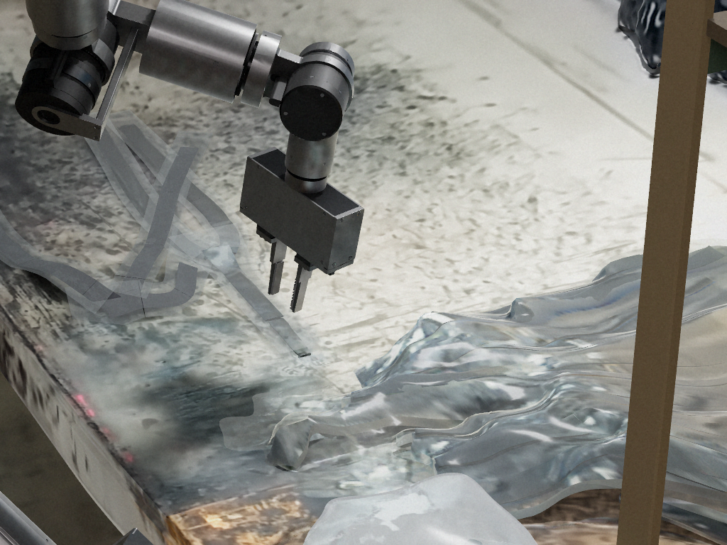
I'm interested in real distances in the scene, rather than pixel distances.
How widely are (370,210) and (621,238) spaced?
33.6 cm

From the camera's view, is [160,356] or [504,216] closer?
[160,356]

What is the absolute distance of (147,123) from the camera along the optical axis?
119.71 inches

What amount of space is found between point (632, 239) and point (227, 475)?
743 millimetres

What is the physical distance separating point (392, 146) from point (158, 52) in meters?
0.87

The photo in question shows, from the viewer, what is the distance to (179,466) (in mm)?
2272

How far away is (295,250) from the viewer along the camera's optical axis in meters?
2.33

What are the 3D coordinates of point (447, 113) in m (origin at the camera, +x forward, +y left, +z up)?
(3.078, -0.123, 0.232)

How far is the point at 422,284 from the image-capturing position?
2.64 m

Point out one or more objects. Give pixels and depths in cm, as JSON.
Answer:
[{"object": "grey forked strap", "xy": [231, 238], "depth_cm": 272.6}, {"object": "long grey strap", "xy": [164, 195], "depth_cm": 282.3}]

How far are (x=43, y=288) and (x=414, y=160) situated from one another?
600 millimetres

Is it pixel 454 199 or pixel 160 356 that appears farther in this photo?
pixel 454 199

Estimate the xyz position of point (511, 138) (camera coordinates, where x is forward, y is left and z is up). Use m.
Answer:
(3.008, -0.212, 0.192)

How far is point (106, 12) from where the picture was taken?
2071 mm

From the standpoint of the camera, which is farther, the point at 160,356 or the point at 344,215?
the point at 160,356

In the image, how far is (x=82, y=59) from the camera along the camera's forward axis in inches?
83.66

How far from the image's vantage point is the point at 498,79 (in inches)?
125.21

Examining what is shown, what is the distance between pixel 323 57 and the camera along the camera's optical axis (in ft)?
7.16
